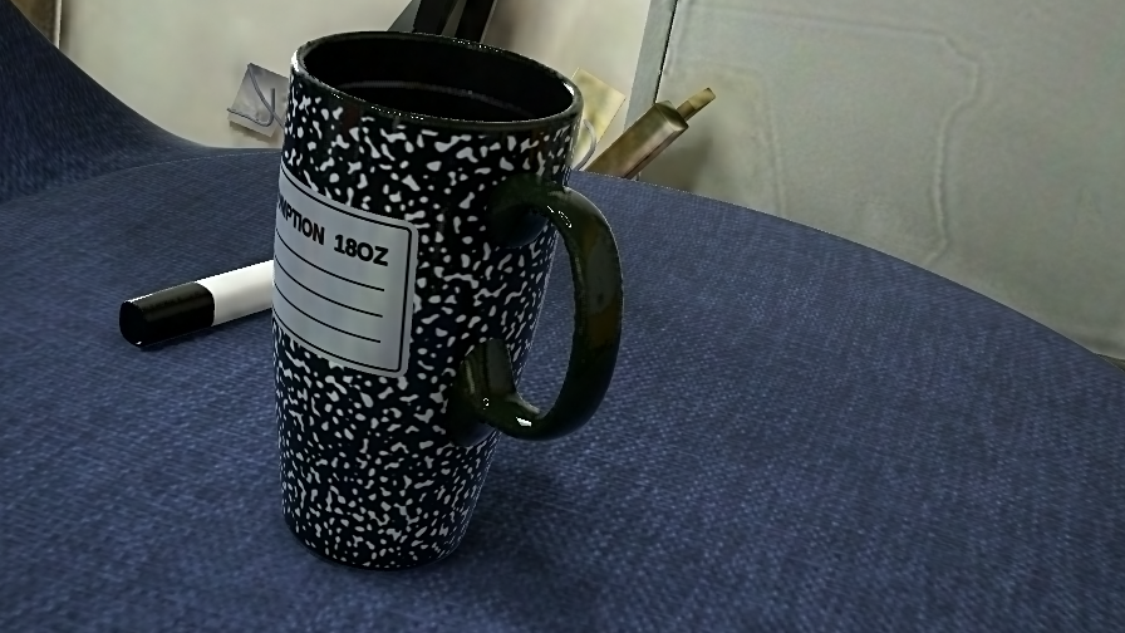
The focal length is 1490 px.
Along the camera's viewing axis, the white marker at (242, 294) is 0.61 m out.
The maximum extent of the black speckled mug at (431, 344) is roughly 0.17 m.
